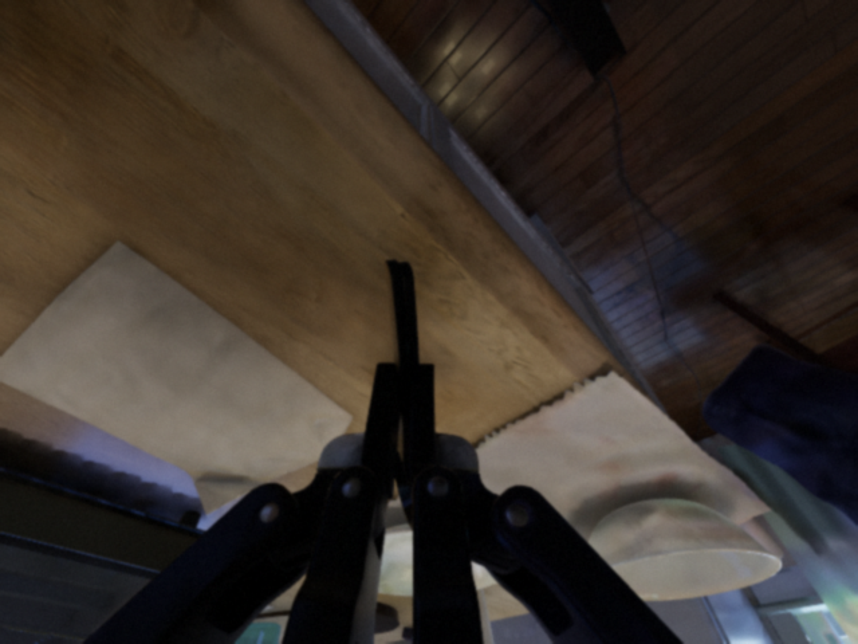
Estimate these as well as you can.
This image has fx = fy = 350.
Q1. Left of the end effector or right of it, where's the white bowl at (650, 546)?
A1. The answer is right.

Q2. how far sideways is the white napkin at (91, 349) from the tool tip
A2. My estimate is 16.7 centimetres to the left.

Q3. Which is closer to the end-of-arm tool, the spot at pixel (342, 148) or the spot at pixel (609, 550)?
A3. The spot at pixel (342, 148) sits closer.

